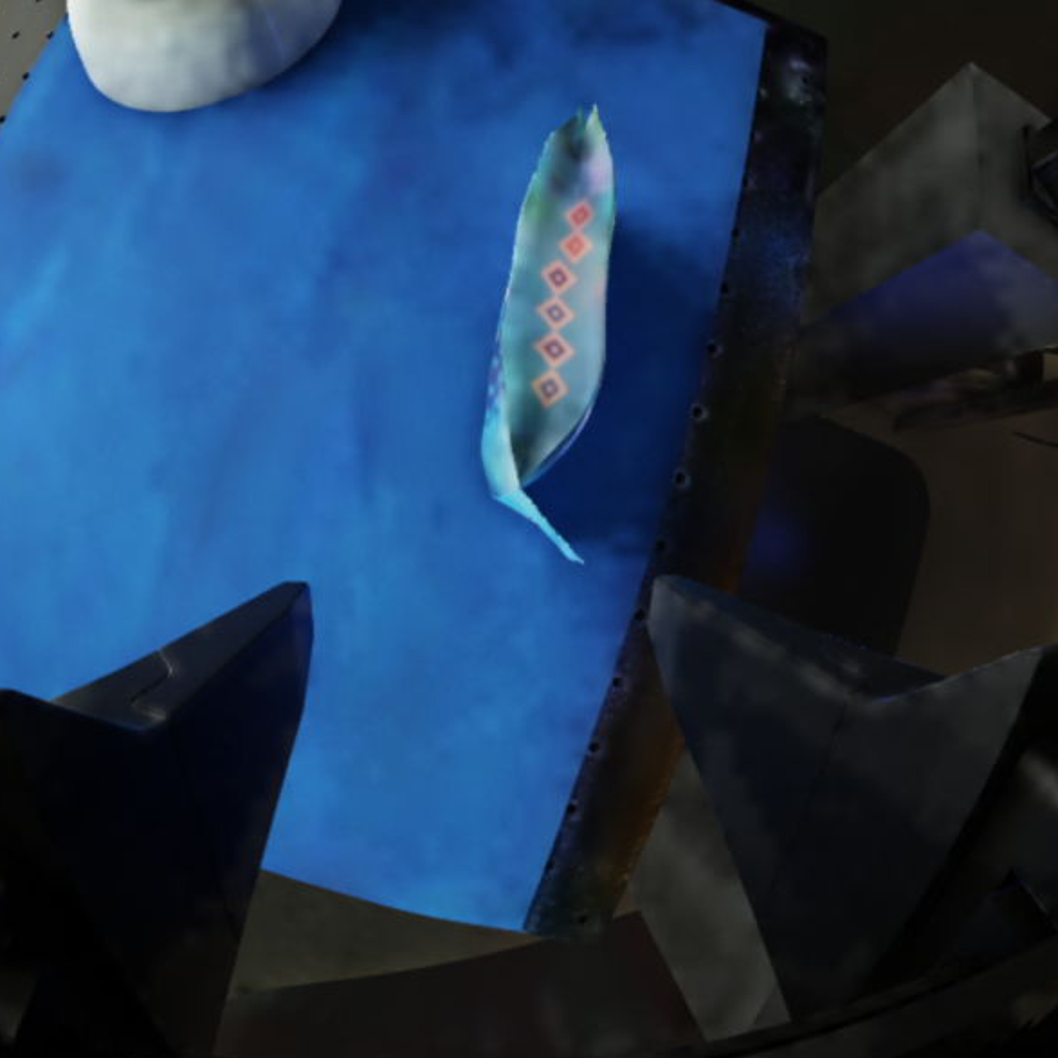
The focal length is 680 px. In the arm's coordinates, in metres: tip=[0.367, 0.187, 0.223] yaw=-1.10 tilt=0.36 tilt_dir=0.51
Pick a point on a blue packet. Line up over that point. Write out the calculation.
Blue packet: pixel (543, 318)
Going straight down, the gripper lands at: (459, 557)
Gap right in the picture ~ 0.025 m
Gap up in the picture ~ 0.077 m
Picture right, in the arm's axes = (cos(yaw), sin(yaw)) = (cos(-1.10), sin(-1.10)) = (0.454, -0.891)
Picture up, in the arm's axes = (-sin(yaw), cos(yaw)) = (0.891, 0.454)
Move = gap right * picture right + gap up * picture up = 0.025 * (0.454, -0.891) + 0.077 * (0.891, 0.454) = (0.080, 0.013) m
Goal = tip + move = (0.367, 0.187) + (0.080, 0.013) = (0.447, 0.200) m
Length of the move = sqrt(0.080**2 + 0.013**2) = 0.081 m
Lined up before the move (within 0.02 m)? 0.081 >= 0.02, so no
